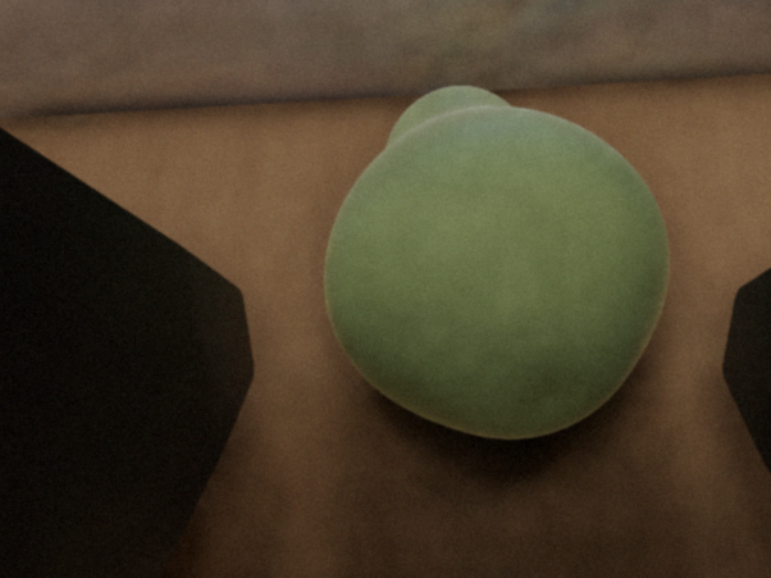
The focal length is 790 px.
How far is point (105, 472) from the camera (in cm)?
5.8
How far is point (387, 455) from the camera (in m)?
0.106
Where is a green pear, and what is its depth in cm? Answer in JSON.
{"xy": [514, 230], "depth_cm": 7.7}
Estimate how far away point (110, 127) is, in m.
0.133
